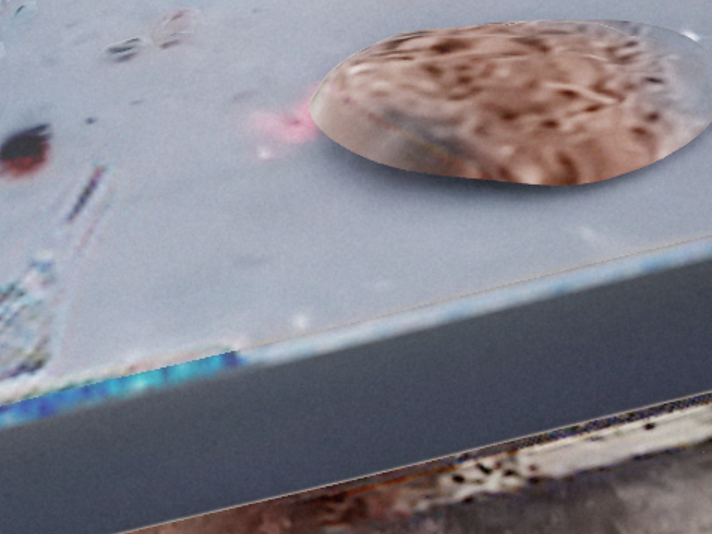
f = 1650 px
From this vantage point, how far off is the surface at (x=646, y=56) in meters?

0.301 meters

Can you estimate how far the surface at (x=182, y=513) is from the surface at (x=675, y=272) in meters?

0.089 meters

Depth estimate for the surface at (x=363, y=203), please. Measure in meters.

0.283 meters

